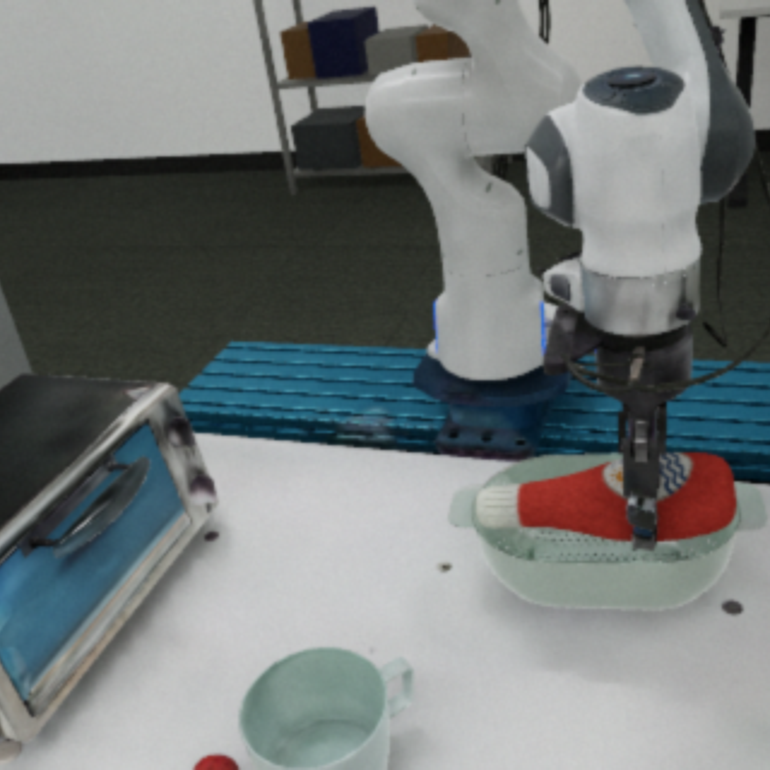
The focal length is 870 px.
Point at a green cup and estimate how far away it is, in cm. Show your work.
Location: (301, 711)
Opposite edges: (240, 708), (403, 708)
Span in the image = 403 - 240 = 163 px
True span: about 14.4 cm
Depth = focal length * true span / span in the image = 870 * 14.4 / 163 = 76.9 cm
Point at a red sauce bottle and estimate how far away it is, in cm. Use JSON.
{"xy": [530, 506], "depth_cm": 79.1}
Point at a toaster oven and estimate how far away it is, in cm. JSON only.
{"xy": [15, 537], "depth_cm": 79.7}
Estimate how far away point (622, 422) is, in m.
0.72
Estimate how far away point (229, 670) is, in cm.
88.3
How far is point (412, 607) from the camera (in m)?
0.92
